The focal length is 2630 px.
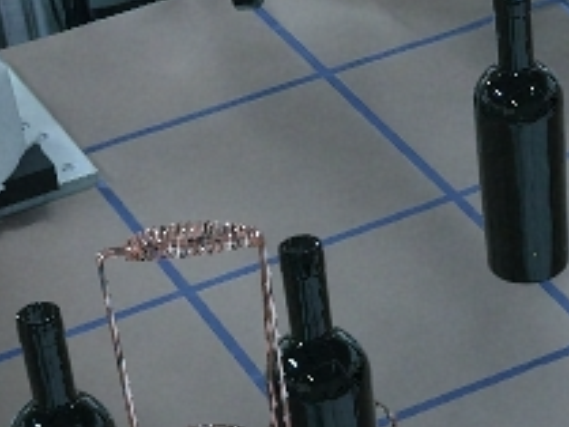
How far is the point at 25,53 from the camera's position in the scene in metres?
2.474

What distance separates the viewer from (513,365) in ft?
6.526

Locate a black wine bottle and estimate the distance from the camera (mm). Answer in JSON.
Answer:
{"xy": [507, 99], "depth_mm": 1984}

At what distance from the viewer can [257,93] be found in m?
2.367

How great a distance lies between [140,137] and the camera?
232.5 centimetres

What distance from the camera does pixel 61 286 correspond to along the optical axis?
2141mm

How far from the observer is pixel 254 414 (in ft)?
6.470

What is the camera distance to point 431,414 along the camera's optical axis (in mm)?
1949

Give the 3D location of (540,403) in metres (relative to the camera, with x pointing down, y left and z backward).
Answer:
(0.142, -0.190, -1.946)

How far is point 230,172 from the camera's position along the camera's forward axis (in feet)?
7.417
